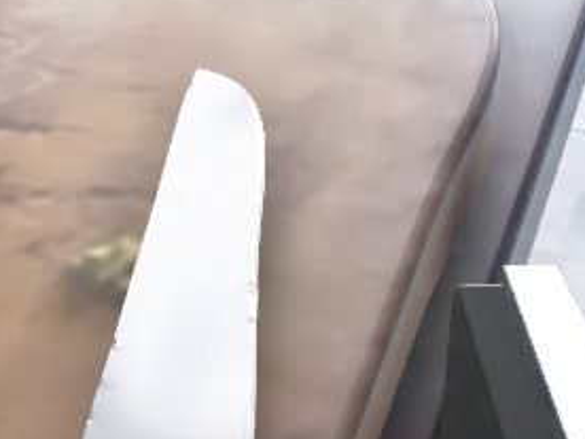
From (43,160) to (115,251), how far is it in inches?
1.06

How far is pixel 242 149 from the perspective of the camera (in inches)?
9.46

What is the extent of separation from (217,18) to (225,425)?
0.11m

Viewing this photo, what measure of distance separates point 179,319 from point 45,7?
98 millimetres

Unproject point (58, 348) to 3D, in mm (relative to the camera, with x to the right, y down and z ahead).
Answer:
(-33, 18, 215)

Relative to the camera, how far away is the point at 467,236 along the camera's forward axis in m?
0.28

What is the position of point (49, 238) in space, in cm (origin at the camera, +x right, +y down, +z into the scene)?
(-3.8, 0.3, 23.4)

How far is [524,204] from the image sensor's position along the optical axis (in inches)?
11.35

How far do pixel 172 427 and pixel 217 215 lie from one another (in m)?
0.04

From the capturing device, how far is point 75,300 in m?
0.22

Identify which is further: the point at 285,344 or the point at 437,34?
the point at 437,34

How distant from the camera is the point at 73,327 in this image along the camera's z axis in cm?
21.8

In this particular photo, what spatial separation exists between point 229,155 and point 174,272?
1.07 inches

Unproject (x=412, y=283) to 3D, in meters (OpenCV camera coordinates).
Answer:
(0.018, 0.010, 0.233)

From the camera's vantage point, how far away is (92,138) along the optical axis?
25.5 cm

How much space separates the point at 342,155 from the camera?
25.4 cm

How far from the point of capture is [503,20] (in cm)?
33.8

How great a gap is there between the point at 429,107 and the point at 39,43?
73 millimetres

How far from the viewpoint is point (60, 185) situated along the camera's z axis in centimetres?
24.5

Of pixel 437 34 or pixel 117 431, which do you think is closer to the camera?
pixel 117 431
